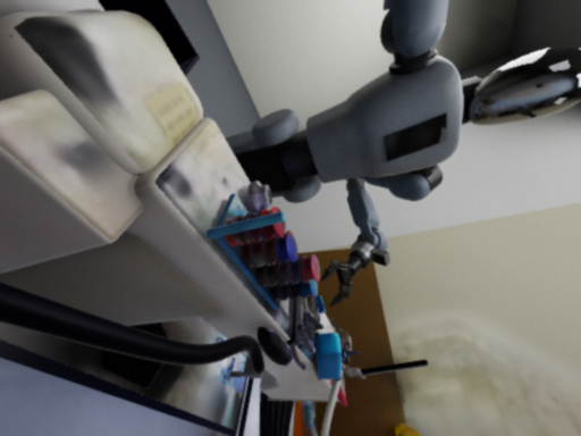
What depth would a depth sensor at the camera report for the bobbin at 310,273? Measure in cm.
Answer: around 16.8 centimetres
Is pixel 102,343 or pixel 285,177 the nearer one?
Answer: pixel 102,343
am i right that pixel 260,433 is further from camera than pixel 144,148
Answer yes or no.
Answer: yes
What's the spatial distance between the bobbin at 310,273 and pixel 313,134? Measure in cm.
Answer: around 53.8 centimetres
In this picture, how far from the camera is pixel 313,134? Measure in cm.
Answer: around 63.7 centimetres
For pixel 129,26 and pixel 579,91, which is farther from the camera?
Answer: pixel 579,91
